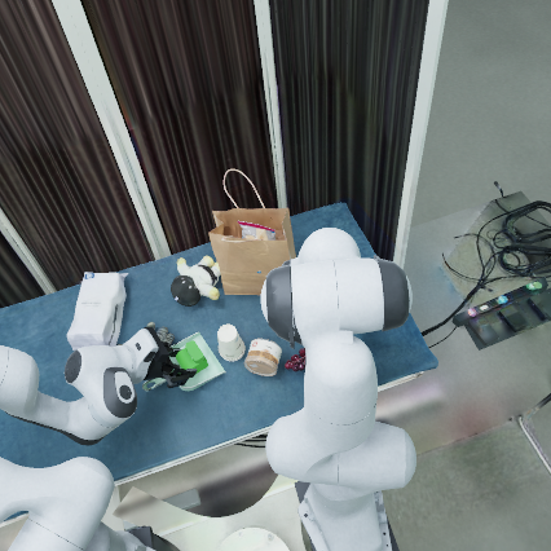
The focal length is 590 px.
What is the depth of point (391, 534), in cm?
122.1
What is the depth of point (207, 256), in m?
1.705
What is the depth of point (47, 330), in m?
1.656
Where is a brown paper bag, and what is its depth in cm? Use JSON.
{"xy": [256, 254], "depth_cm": 149.1}
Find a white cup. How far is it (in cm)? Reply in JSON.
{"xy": [226, 339], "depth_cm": 147.8}
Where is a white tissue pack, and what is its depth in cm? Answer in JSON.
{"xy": [93, 317], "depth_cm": 154.4}
